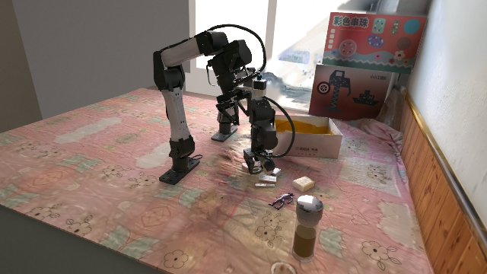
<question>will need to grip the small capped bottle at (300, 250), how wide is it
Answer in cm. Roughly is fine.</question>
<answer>6 cm</answer>
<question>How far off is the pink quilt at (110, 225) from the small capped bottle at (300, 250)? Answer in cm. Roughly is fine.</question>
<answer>56 cm</answer>
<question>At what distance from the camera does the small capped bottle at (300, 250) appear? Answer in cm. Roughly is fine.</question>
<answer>73 cm</answer>
